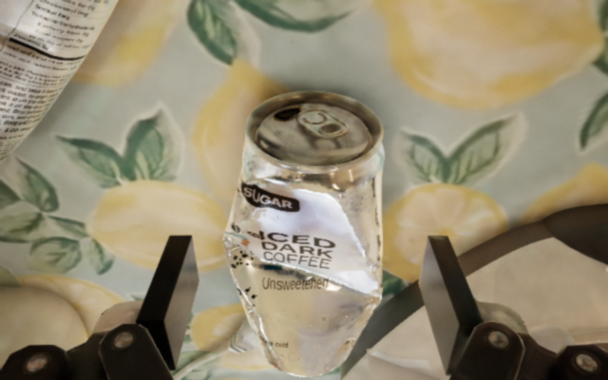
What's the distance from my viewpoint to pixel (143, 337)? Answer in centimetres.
11.4cm

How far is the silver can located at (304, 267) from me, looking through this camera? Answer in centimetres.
23.3cm

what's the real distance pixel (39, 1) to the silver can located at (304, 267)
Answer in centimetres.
15.4cm

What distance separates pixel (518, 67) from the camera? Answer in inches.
7.9in

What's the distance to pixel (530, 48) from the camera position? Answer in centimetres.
19.4cm

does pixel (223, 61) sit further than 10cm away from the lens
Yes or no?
Yes

